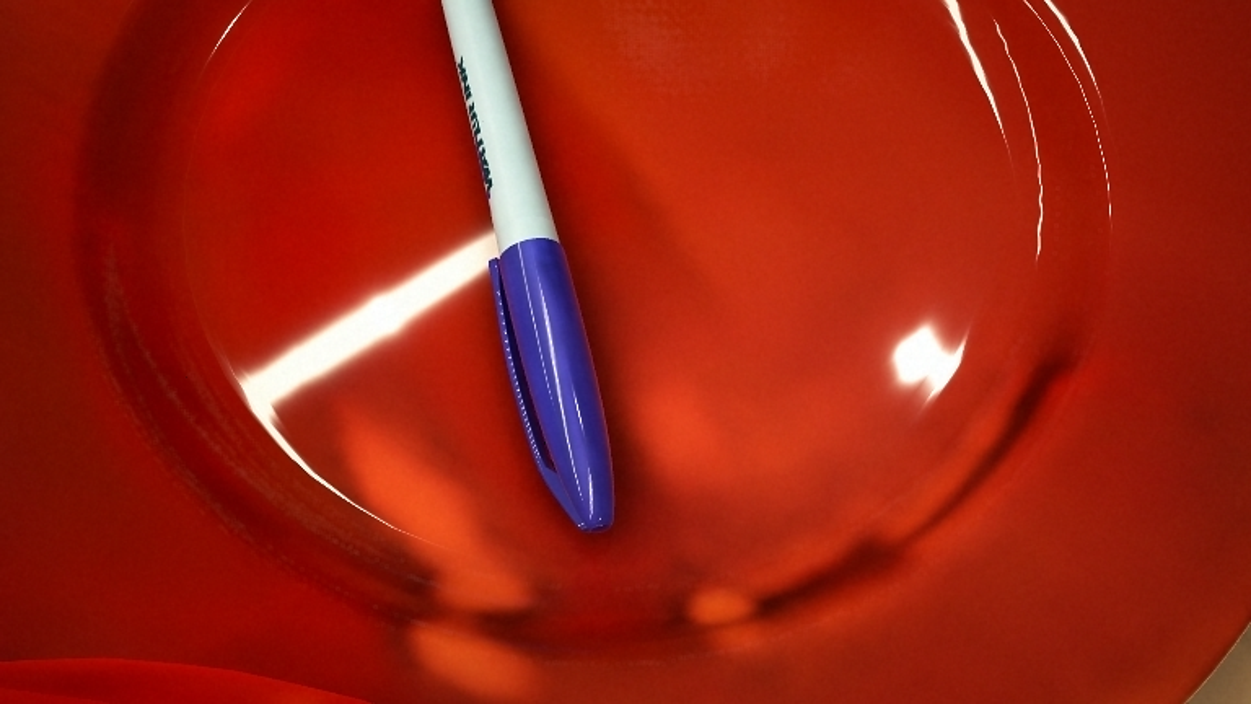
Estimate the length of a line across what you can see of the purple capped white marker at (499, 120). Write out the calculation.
Physical span: about 1.0 cm
Edge pixels: (470, 128), (524, 115)
Span in the image = sqrt((524 - 470)^2 + (128 - 115)^2) = 56 px
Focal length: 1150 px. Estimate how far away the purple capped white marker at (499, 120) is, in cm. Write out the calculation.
Distance = focal length * physical span / span in the image = 1150 * 1.0 / 56 = 20.5 cm
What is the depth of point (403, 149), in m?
0.223
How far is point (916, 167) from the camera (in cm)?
22.6
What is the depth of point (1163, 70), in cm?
22.0
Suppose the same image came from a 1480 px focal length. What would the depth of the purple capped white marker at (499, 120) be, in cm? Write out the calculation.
Distance = focal length * physical span / span in the image = 1480 * 1.0 / 56 = 26.4 cm
